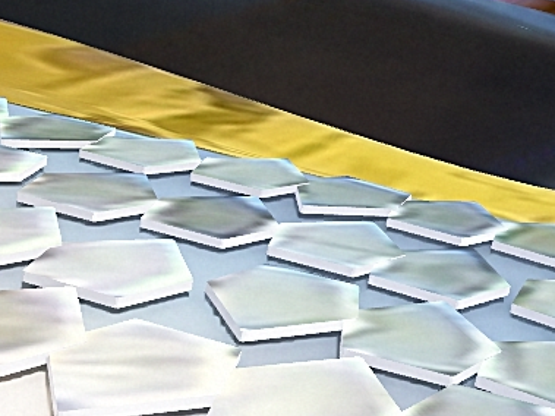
For this image, determine the depth of point 3,265. I need it in cm. No need to be exact. Digits only. 35
For this image, determine the depth of point 363,303. I need it in cm. No need to be exact. Digits only. 36
For this image, determine the depth of point 519,353. I need it in cm. No need to be exact. Digits only. 33
For this image, determine the depth of point 53,328. I need it in cm. No need to be exact. Digits only. 30
For this image, determine the depth of point 160,333. I need it in cm. No need to be exact. Digits only. 31
For this image, determine the depth of point 460,254. I need it in cm. No need to be exact. Digits only. 41
Tell me the distance between point 3,265 and point 460,254. I need it in cm. No need to be exact. Digits only. 15
Are the camera and point 119,119 separated by more than 30 cm? yep
